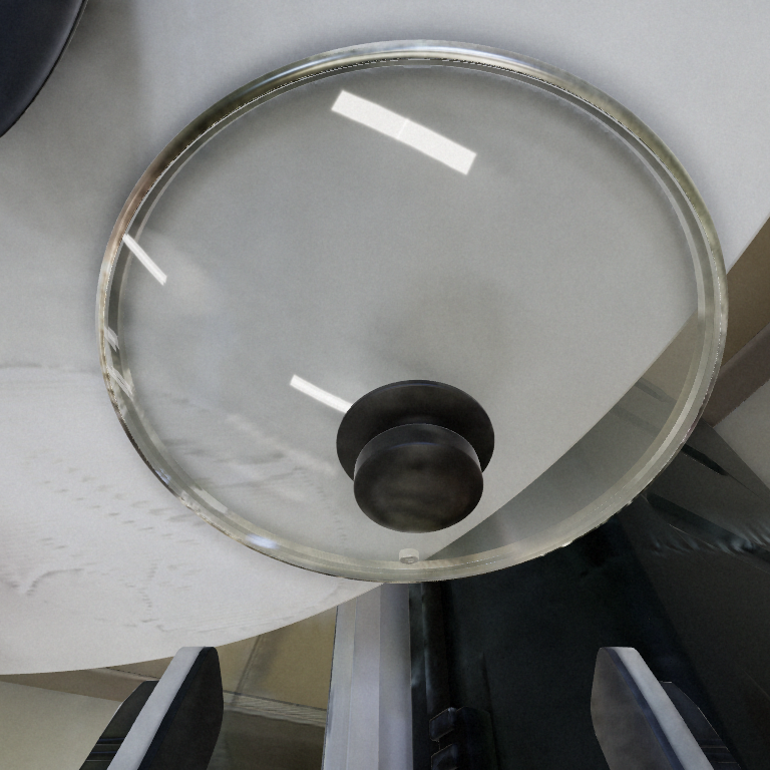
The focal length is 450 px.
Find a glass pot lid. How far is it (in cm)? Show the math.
Pixel: (506, 354)
Endpoints: (95, 311), (727, 311)
Apparent size = 727 - 95 = 632 px
Actual size ≈ 22.5 cm
Distance from the camera = focal length · actual size / apparent size = 450 · 22.5 / 632 = 16.0 cm
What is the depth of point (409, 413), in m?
0.155
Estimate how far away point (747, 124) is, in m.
0.141
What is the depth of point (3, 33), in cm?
11.2
